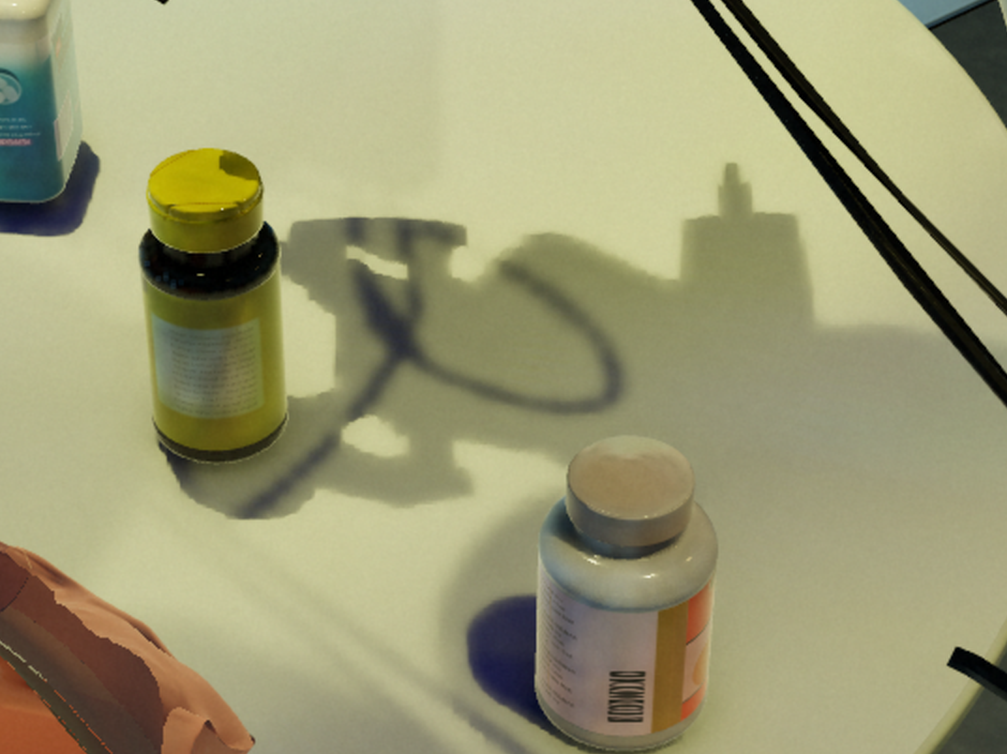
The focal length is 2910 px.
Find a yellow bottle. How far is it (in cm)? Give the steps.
Location: (225, 344)
Edges: (146, 348), (282, 339)
Span in the image = √((282 - 146)² + (348 - 339)²) = 136 px
Physical span ≈ 4.8 cm
Distance = focal length × physical span / span in the image = 2910 × 4.8 / 136 = 102.7 cm
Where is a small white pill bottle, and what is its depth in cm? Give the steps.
Location: (657, 644)
Edges: (536, 620), (712, 628)
Span in the image = √((712 - 536)² + (628 - 620)²) = 176 px
Physical span ≈ 5.6 cm
Distance = focal length × physical span / span in the image = 2910 × 5.6 / 176 = 92.6 cm
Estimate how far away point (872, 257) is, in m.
1.143
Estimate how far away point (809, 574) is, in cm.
100.2
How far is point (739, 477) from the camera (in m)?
1.042
